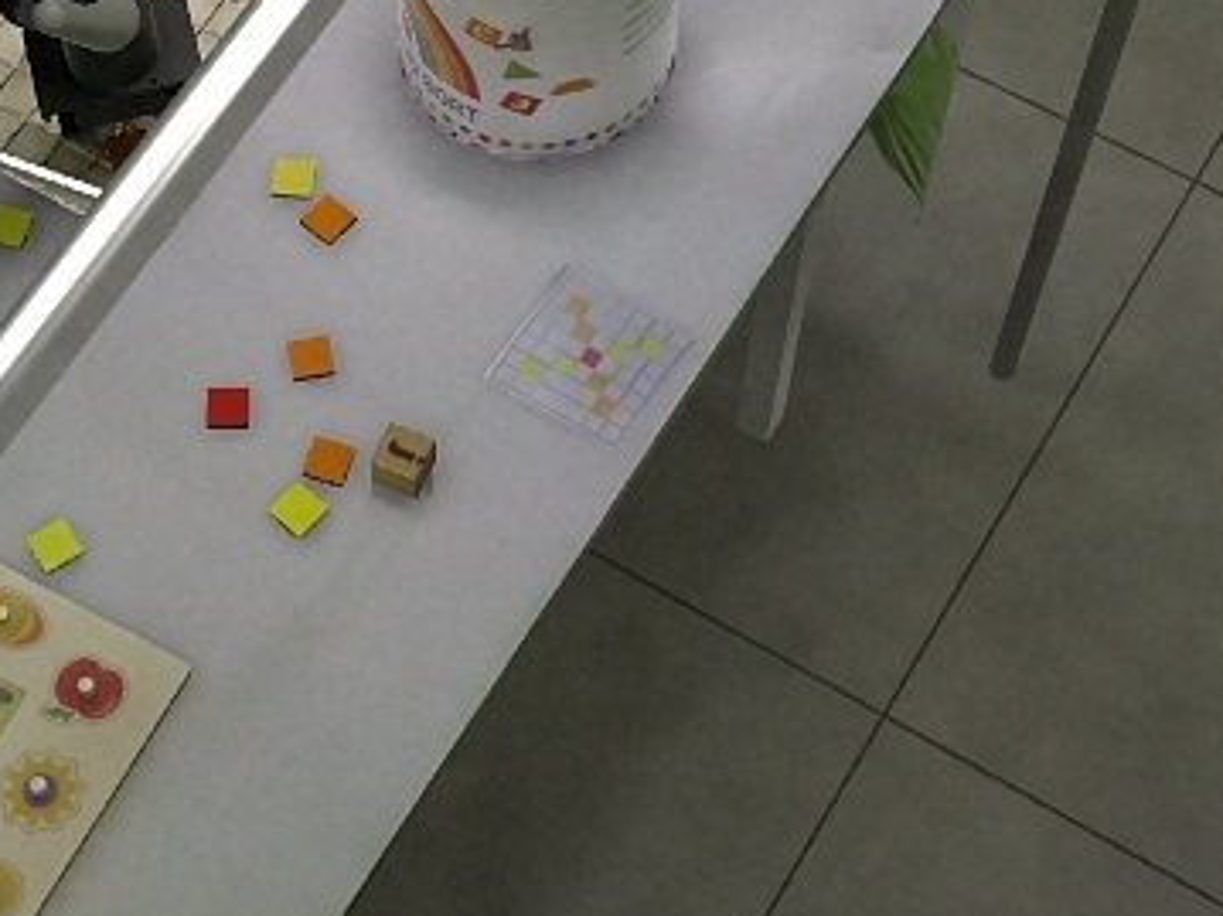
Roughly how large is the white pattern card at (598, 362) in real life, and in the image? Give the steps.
Real size ≈ 9.1 cm
Edges: (525, 320), (653, 394)
Size in the image = sqrt((653 - 525)^2 + (394 - 320)^2) = 148 px
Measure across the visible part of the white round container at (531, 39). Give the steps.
Real size ≈ 17.4 cm
Edges: (398, 46), (677, 33)
Size in the image = sqrt((677 - 398)^2 + (46 - 33)^2) = 279 px
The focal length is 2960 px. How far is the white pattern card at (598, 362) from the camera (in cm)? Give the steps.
Distance from the camera = focal length * real size / size in the image = 2960 * 9.1 / 148 = 182.0 cm
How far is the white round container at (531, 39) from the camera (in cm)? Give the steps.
Distance from the camera = focal length * real size / size in the image = 2960 * 17.4 / 279 = 184.6 cm
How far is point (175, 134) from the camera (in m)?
0.667
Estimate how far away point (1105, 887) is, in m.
2.362
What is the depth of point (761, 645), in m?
2.480
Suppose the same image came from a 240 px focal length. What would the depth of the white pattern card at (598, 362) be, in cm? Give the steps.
Distance from the camera = focal length * real size / size in the image = 240 * 9.1 / 148 = 14.8 cm
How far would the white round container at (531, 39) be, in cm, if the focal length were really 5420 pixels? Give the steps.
Distance from the camera = focal length * real size / size in the image = 5420 * 17.4 / 279 = 338.0 cm
